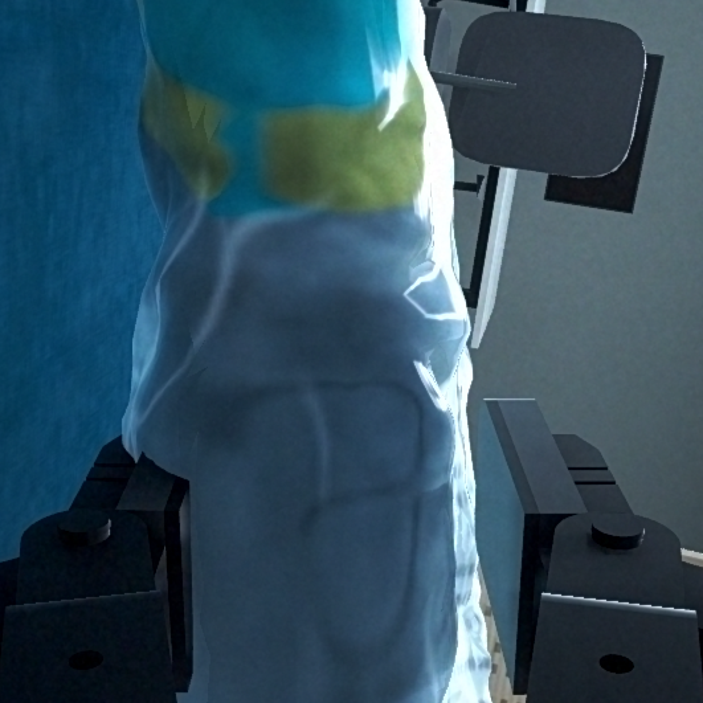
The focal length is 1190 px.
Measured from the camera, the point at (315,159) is 11.8 cm away.
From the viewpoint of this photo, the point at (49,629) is 8.9 cm away.
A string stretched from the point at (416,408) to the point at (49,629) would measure 4.9 cm.
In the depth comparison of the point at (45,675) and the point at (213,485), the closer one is the point at (45,675).
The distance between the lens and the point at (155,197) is 14.3 cm.
